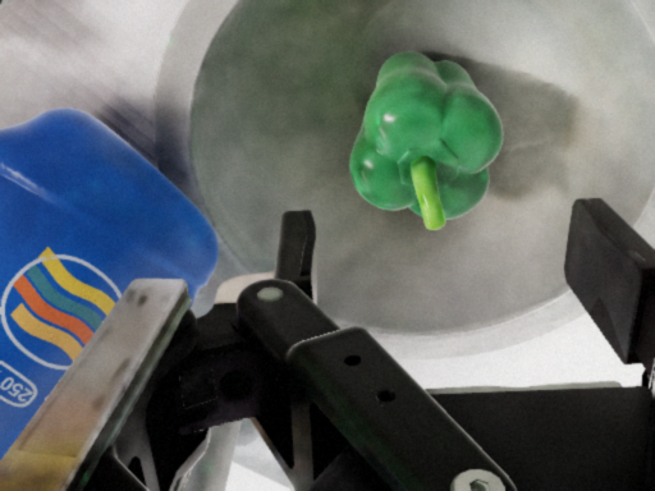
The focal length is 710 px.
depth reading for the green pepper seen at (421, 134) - 21.2 cm
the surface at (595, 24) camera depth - 21.7 cm
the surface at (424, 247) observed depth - 27.7 cm
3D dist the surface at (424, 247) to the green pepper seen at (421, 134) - 7.4 cm
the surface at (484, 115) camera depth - 21.1 cm
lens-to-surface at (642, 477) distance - 8.4 cm
